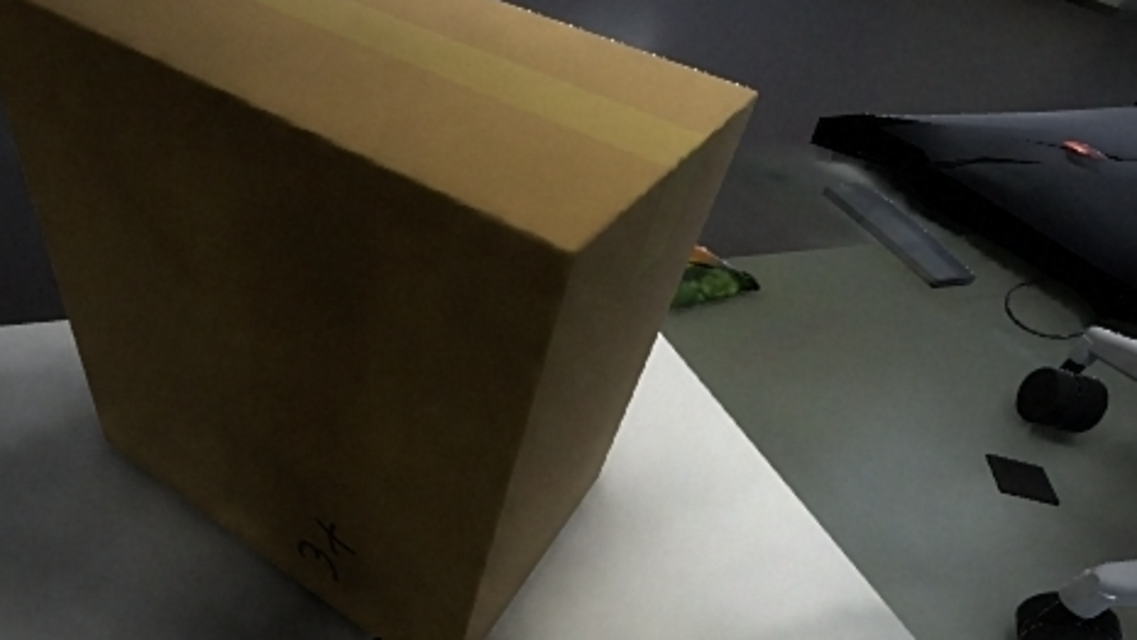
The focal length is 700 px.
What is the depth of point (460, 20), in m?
0.39
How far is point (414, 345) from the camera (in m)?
0.29
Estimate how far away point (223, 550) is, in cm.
50.1
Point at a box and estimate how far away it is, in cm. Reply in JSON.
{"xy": [328, 355], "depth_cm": 33.1}
